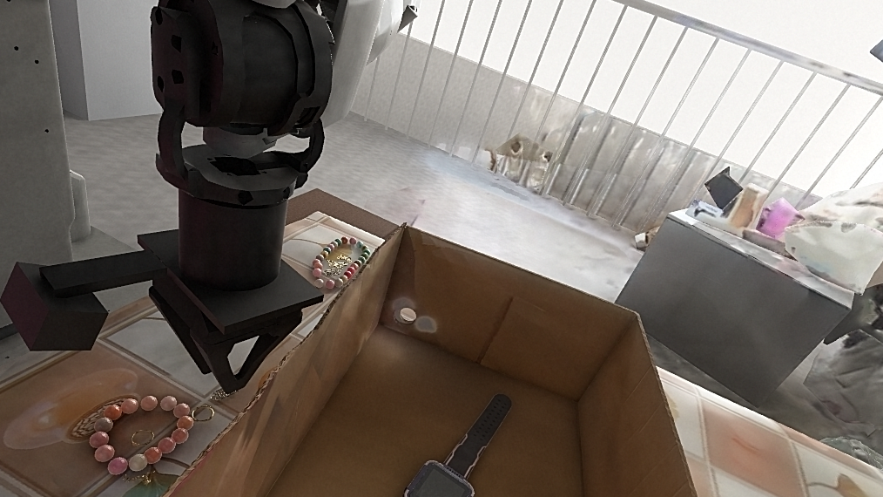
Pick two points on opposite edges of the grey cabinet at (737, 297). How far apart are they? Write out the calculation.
Real size: about 45.5 cm
Opposite edges: (696, 367), (767, 249)
Apparent size = sqrt((767 - 696)^2 + (367 - 249)^2) = 138 px
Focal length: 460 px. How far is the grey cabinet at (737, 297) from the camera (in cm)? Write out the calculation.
Depth = focal length * real size / apparent size = 460 * 45.5 / 138 = 151.7 cm
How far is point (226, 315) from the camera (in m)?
0.249
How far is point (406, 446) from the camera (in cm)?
35.2
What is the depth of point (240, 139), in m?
0.238
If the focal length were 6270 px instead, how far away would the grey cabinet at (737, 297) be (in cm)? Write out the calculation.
Depth = focal length * real size / apparent size = 6270 * 45.5 / 138 = 2067.3 cm
